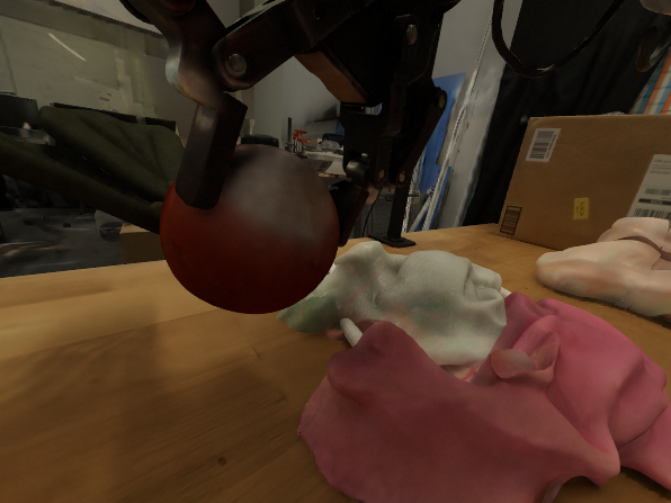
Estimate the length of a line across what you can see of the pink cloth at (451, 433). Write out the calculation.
True size ≈ 18.7 cm
Endpoints: (315, 463), (665, 387)
Size in pixels = √((665 - 315)² + (463 - 387)²) = 358 px
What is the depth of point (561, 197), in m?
0.628
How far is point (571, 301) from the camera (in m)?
0.367
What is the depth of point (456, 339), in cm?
20.0
